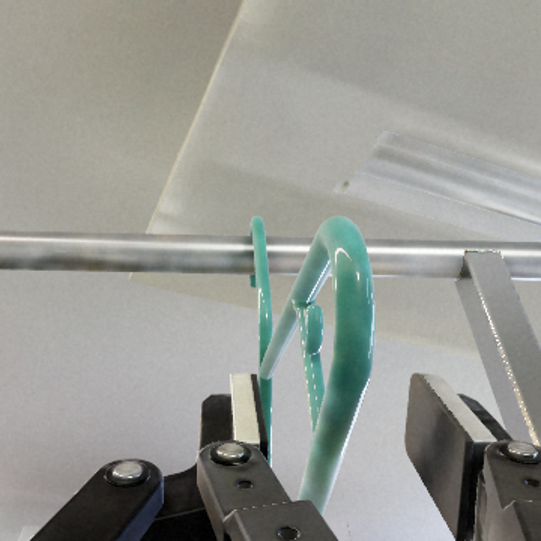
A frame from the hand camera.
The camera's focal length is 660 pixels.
The lateral shift required before the jaws line up with the spot at (245,259) is 7 mm to the left.
The fingertips would draw level with the spot at (245,259) after a forward move of 252 mm.
